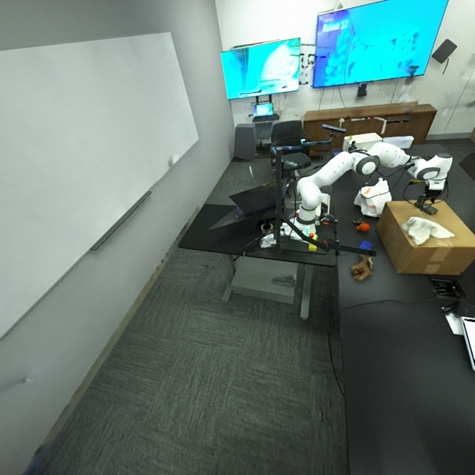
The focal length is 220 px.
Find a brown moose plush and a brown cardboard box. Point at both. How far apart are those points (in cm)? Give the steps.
Brown moose plush: pixel (361, 266), depth ~ 147.9 cm
Brown cardboard box: pixel (440, 257), depth ~ 129.5 cm
Offset across the image ~ 37.9 cm
Depth offset = 147.9 - 129.5 = 18.4 cm
Distance = sqrt(offset across the image**2 + depth offset**2) = sqrt(37.9**2 + 18.4**2) = 42.1 cm
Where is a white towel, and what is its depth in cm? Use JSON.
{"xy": [422, 234], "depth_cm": 129.4}
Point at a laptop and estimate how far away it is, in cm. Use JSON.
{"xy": [248, 201], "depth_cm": 154.3}
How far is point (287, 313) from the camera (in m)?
2.119
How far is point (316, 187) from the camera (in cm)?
132.9
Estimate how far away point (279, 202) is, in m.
1.252
